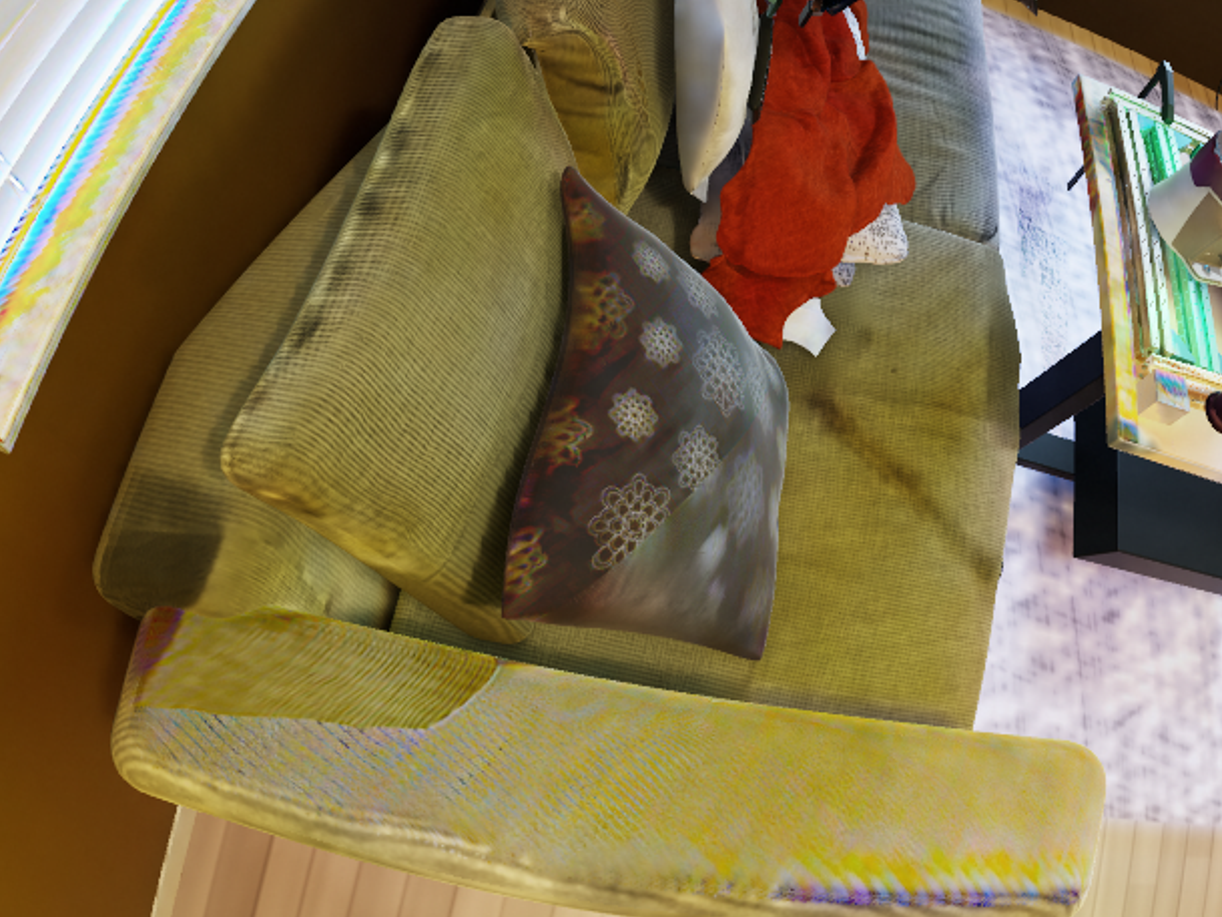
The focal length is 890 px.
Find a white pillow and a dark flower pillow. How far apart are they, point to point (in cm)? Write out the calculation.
White pillow: pixel (721, 79), depth ≈ 100.4 cm
Dark flower pillow: pixel (594, 534), depth ≈ 80.9 cm
Offset in the image plane ≈ 54.9 cm
Depth offset = 100.4 - 80.9 = 19.5 cm
Distance = sqrt(offset in the image plane^2 + depth offset^2) = sqrt(54.9^2 + 19.5^2) = 58.3 cm
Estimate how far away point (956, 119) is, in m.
1.47
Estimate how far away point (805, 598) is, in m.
1.13
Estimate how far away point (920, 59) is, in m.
1.53
